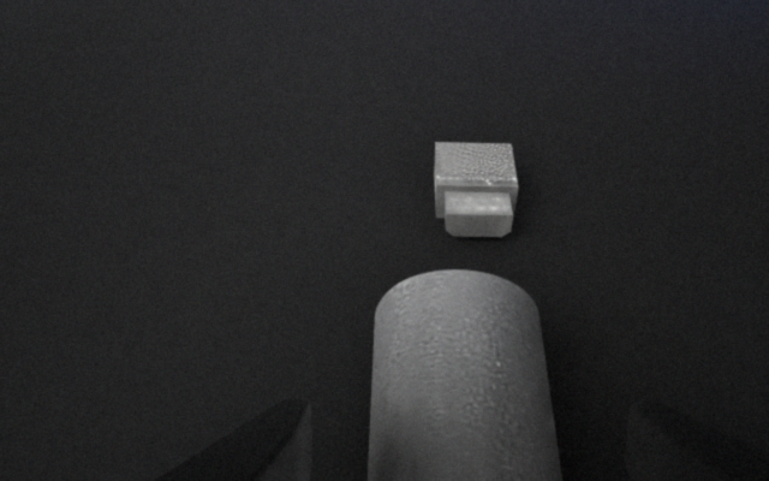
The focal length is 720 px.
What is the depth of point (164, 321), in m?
0.17
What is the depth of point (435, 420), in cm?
11.8
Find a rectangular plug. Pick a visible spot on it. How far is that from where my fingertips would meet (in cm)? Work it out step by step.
Where the fingertips would meet: at (468, 435), depth ≈ 10.7 cm
Rectangular plug: at (482, 173), depth ≈ 18.8 cm
Forward = object depth - fingertip depth = 18.8 - 10.7 = 8.1 cm
Right of the fingertips ≈ 1.3 cm
Down from the fingertips ≈ -4.6 cm
Total distance = √(forward² + right² + down²) = √(8.1² + 1.3² + (-4.6)²) = 9.4 cm
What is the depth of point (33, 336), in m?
0.17
